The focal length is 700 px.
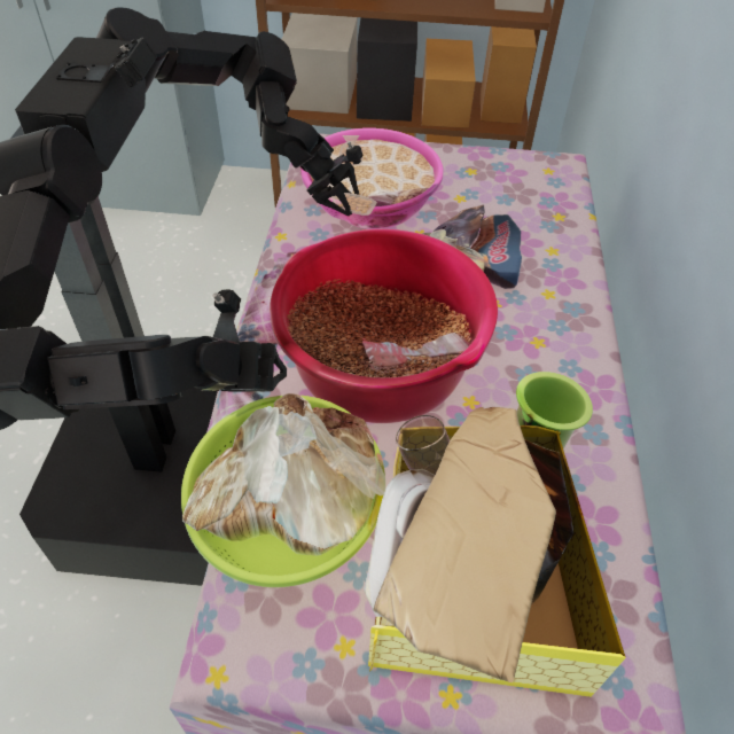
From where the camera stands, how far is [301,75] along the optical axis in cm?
264.0

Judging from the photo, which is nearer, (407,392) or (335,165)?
(407,392)

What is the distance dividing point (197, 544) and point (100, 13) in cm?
217.0

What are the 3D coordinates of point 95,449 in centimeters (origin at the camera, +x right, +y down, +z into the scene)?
(-78.5, 23.7, 202.2)

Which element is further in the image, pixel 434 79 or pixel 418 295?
pixel 434 79

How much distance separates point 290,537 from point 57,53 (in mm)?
2334

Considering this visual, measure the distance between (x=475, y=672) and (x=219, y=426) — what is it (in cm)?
56.2

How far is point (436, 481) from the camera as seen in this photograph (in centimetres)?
101.7

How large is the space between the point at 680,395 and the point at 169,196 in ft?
7.561

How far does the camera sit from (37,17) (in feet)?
8.168

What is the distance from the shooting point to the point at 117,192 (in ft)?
9.949

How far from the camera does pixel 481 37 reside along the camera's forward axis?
2.828 metres

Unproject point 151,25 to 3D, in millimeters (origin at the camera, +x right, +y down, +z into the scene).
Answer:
(-411, -652, 1334)

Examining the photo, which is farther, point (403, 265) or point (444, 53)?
point (444, 53)

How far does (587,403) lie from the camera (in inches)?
46.33

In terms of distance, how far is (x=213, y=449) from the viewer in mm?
1193

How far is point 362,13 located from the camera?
2391 mm

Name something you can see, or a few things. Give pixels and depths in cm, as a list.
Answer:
- brown cardboard sheet [449, 574]: 90.0 cm
- large pink bowl [426, 272]: 145.0 cm
- bright green plastic container [559, 407]: 125.5 cm
